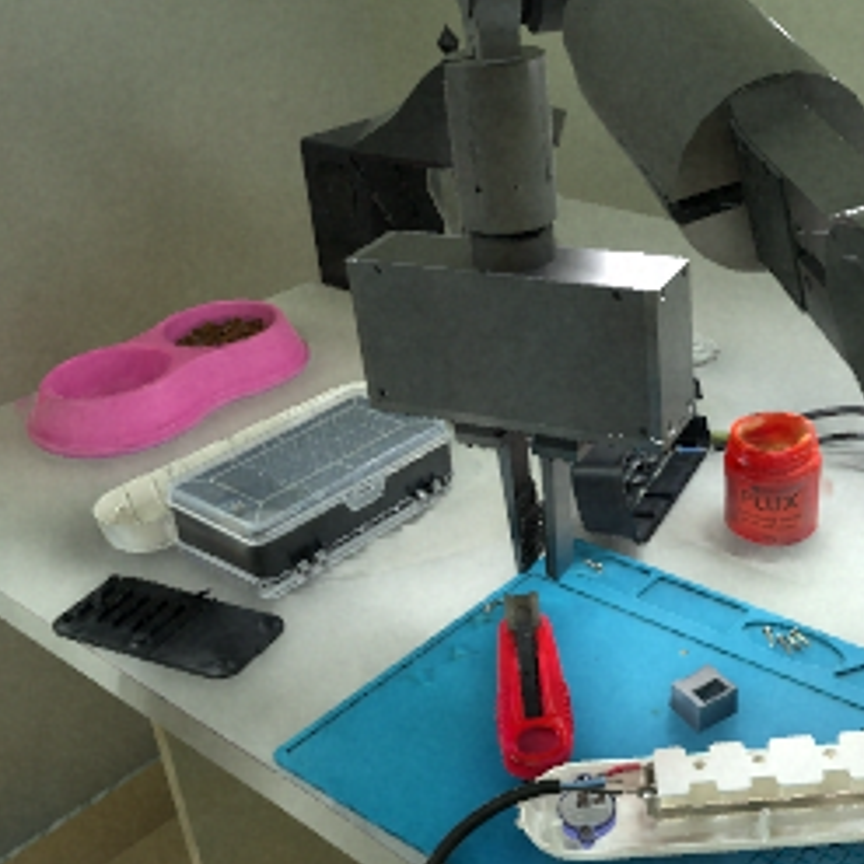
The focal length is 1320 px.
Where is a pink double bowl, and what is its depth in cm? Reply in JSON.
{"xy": [78, 407], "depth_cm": 91.8}
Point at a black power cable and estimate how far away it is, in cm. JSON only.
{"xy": [536, 785], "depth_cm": 56.7}
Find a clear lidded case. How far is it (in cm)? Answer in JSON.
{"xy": [222, 508], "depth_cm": 74.2}
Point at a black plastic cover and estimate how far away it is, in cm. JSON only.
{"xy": [201, 641], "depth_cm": 71.9}
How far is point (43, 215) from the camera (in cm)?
134.7
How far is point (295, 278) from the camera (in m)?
1.62
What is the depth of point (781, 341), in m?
1.03
